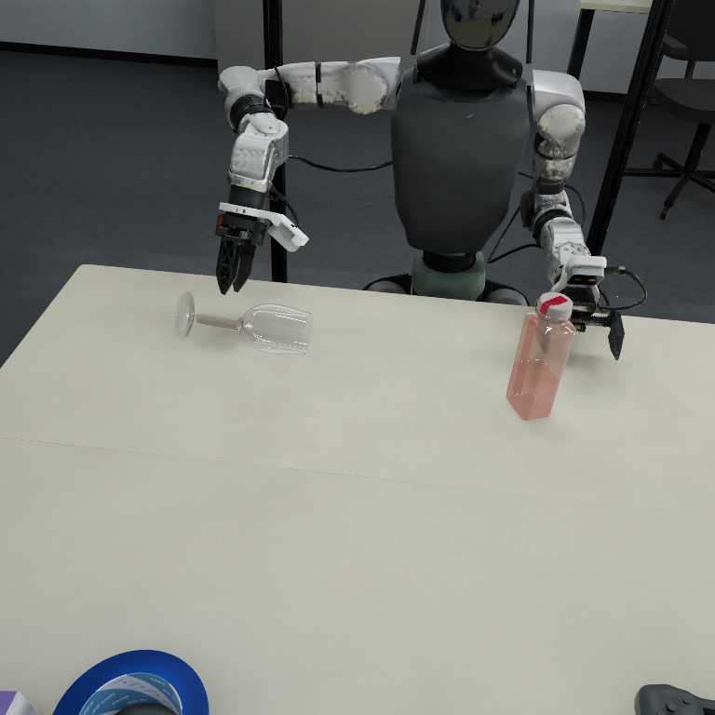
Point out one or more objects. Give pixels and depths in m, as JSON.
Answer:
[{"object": "clear wine glass", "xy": [287, 338], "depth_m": 0.930}, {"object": "blue tape roll", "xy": [164, 673], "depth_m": 0.561}, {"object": "white bottle cap", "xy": [555, 303], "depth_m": 0.807}]

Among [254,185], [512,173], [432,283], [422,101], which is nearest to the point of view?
[254,185]

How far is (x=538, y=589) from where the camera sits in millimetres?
694

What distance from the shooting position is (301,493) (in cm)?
77.7

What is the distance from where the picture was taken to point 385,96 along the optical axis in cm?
103.3

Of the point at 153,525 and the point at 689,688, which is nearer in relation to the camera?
the point at 689,688

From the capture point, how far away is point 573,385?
95.0 cm

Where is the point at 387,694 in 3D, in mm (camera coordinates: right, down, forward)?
(26, 291, 604)

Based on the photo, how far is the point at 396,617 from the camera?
0.663 meters

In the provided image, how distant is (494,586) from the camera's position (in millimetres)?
695

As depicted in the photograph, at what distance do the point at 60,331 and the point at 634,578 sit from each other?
801mm

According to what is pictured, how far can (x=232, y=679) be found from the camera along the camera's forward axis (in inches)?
23.96

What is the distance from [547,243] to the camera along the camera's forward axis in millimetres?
1055

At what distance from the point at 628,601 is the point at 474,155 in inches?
25.73

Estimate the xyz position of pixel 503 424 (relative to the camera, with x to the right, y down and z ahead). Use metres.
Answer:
(0.184, 0.084, 0.883)

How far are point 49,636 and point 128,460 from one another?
8.62 inches

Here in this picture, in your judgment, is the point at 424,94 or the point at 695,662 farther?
the point at 424,94

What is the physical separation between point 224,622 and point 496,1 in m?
0.817
